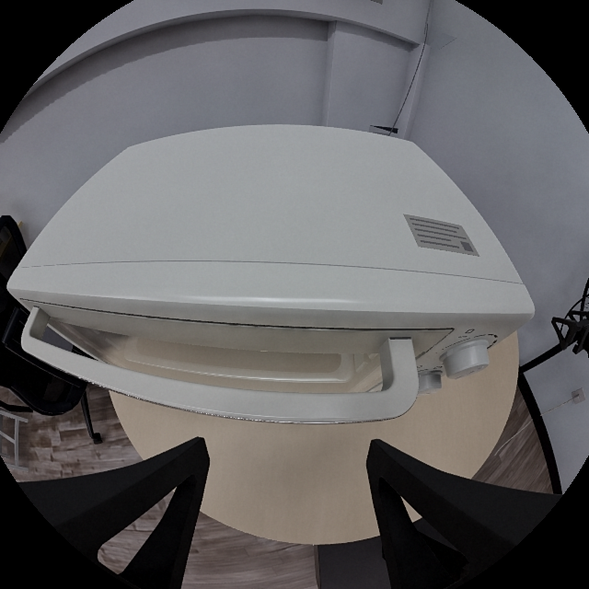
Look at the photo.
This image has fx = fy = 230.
Ranking pixel x=281, y=107 and the standing fan at x=520, y=371 by distance from the camera, which comes out farther?

Pixel x=281, y=107.

what is distance of pixel x=526, y=190 to the camera
Use inches.

27.0 inches.

Which has the larger depth value, pixel x=221, y=346 or pixel x=458, y=131?

Pixel x=458, y=131 is farther.

Range to pixel x=366, y=515? Use inches.

The camera is 8.3 inches from pixel x=366, y=515.

Along the viewing direction, how far away is pixel x=237, y=51? Use inches.

Roughly 28.4 inches from the viewpoint.

